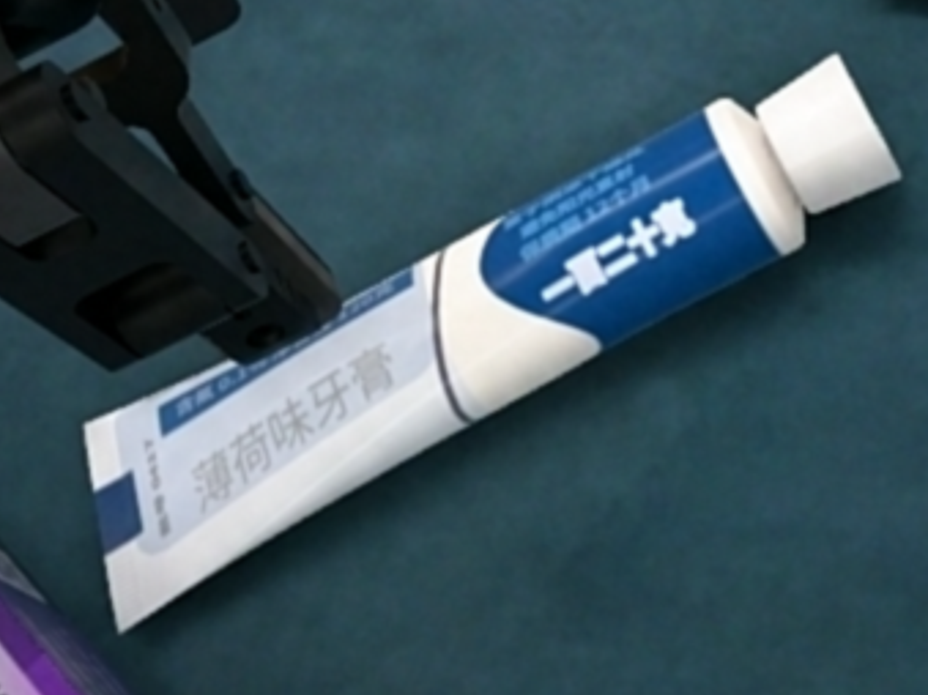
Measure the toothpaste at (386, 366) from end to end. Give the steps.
Physical size ≈ 17.7 cm
Edges: (101, 529), (771, 148)
Size in pixels = √((771 − 101)² + (529 − 148)²) = 771 px
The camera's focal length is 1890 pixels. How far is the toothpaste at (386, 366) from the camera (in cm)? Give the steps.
Depth = focal length × physical size / size in pixels = 1890 × 17.7 / 771 = 43.4 cm
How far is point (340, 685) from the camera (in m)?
0.406
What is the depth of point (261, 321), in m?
0.301
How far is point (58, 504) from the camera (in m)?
0.446
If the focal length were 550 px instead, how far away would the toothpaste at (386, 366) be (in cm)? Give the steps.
Depth = focal length × physical size / size in pixels = 550 × 17.7 / 771 = 12.6 cm
